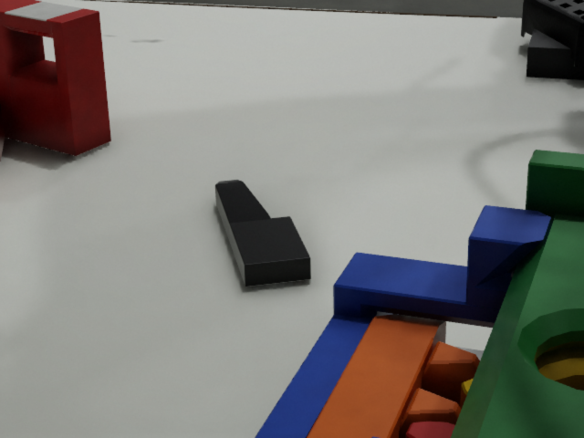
**I want to know how far the spot at pixel x=96, y=69 is from the wedge at x=268, y=240.
A) 1.9 inches B) 4.1 inches**
B) 4.1 inches

**I want to know how far the spot at pixel x=265, y=72 is from the spot at pixel x=262, y=263.
A) 12.5 inches B) 6.8 inches C) 2.0 inches D) 3.7 inches**
B) 6.8 inches

**I want to know how far the spot at pixel x=189, y=151 is from the spot at pixel x=292, y=350.
A) 0.6 inches B) 4.9 inches C) 2.5 inches D) 1.2 inches**
B) 4.9 inches

**I want to know how far the spot at pixel x=193, y=10 is from the spot at pixel x=206, y=113.
A) 5.7 inches B) 21.3 inches C) 11.0 inches D) 41.2 inches**
A) 5.7 inches

**What's the camera's distance to the wedge at x=268, y=240?
A) 3.2 inches B) 11.2 inches C) 4.9 inches D) 7.4 inches**
B) 11.2 inches

**The spot at pixel x=262, y=263 vs the spot at pixel x=96, y=69: is the first one farther from the camera?
A) Yes B) No**
B) No

**Let me know the depth of the spot at pixel x=189, y=151.
A) 14.2 inches B) 8.8 inches**
A) 14.2 inches

